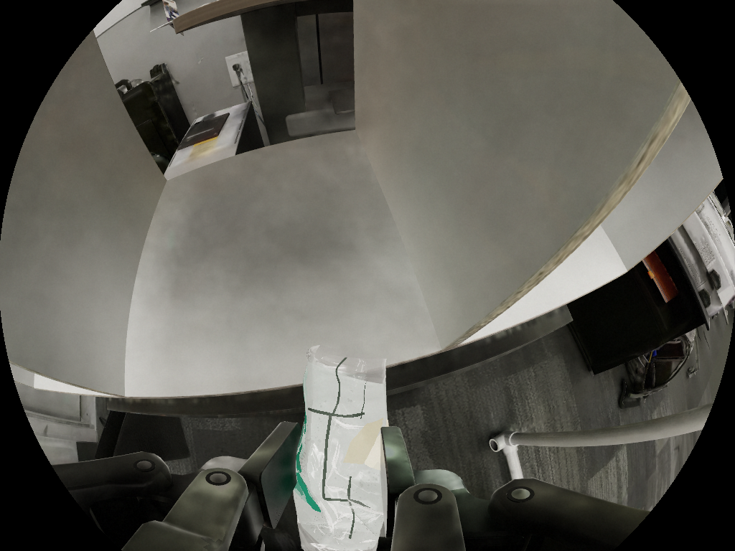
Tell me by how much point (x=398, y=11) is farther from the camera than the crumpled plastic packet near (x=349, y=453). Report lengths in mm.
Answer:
31 millimeters.
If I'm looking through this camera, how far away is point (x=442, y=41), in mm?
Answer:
75 millimeters.
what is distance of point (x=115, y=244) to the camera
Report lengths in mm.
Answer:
168 millimeters.
